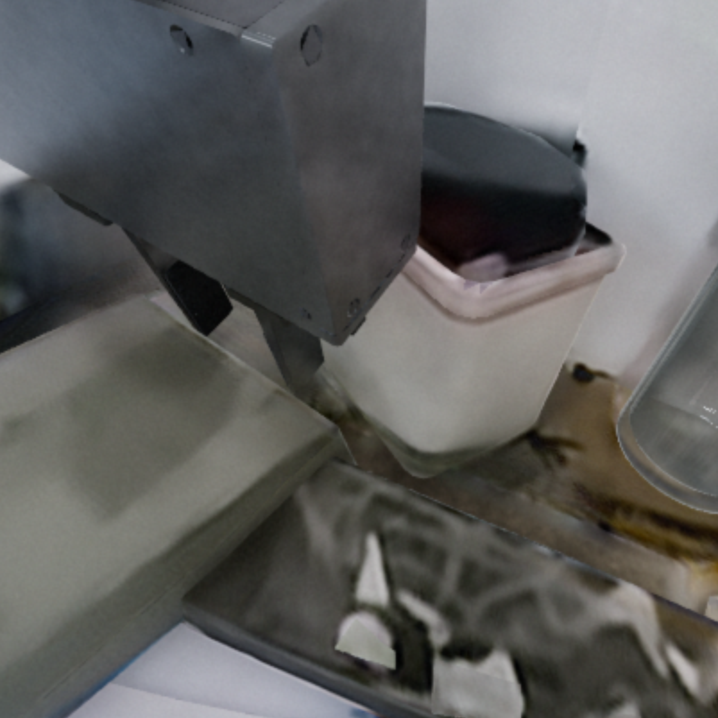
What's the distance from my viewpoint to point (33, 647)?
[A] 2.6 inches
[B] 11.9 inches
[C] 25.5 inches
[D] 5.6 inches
D
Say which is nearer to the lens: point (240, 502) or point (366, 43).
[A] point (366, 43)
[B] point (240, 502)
A
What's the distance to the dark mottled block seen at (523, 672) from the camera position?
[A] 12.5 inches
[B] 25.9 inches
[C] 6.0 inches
C
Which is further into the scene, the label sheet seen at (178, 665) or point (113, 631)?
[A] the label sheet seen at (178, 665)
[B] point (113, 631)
A
